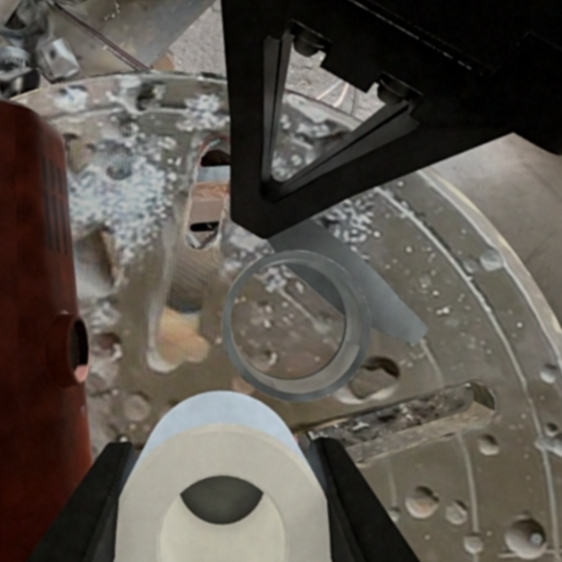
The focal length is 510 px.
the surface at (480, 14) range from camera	2.6 inches.
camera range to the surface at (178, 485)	3.2 inches.
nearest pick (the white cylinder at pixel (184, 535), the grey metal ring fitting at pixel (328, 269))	The white cylinder.
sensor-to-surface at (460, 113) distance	4.0 inches.
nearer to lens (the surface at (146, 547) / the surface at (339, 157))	The surface at (146, 547).
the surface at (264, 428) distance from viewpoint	3.5 inches.
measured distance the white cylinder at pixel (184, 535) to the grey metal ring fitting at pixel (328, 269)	2.9 inches.
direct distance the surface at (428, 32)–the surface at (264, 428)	2.6 inches.
